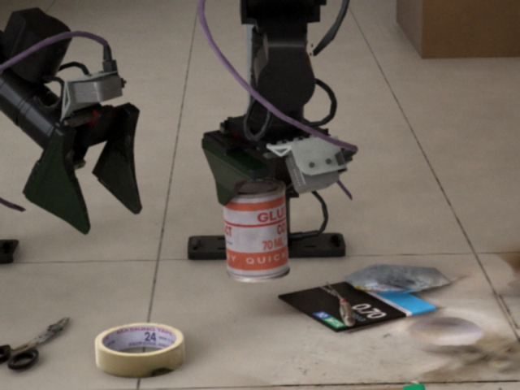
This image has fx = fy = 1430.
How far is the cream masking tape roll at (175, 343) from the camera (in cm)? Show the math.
True span ~ 9.0 cm
Edge pixels: (95, 350), (184, 350)
Span in the image = 184 - 95 = 89 px
Depth = focal length * true span / span in the image = 1430 * 9.0 / 89 = 144.6 cm
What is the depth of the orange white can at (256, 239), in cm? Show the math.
True span ~ 7.9 cm
Edge pixels: (255, 212), (258, 281)
Span in the image = sqrt((258 - 255)**2 + (281 - 212)**2) = 69 px
Depth = focal length * true span / span in the image = 1430 * 7.9 / 69 = 163.7 cm
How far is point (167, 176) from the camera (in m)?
2.188
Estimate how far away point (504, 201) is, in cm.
203.3
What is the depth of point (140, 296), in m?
1.682
